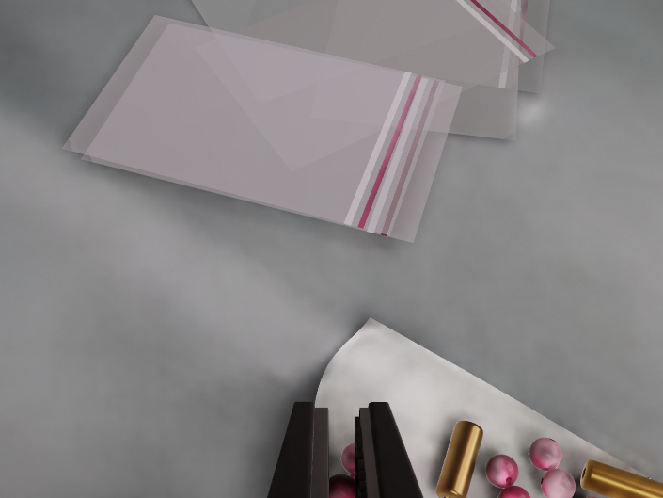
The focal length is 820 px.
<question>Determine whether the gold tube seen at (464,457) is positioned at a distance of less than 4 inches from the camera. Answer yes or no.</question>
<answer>No</answer>
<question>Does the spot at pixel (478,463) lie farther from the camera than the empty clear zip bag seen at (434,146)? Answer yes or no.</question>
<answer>No</answer>
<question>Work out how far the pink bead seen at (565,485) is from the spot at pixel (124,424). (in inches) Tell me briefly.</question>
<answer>Just about 4.3 inches.</answer>
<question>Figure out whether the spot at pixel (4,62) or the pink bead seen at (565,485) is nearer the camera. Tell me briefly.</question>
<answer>That's the pink bead seen at (565,485).</answer>
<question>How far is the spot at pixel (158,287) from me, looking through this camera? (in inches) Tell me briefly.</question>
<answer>About 9.3 inches.</answer>
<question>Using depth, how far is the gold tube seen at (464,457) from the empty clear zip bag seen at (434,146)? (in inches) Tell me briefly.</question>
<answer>Estimated: 4.1 inches.</answer>
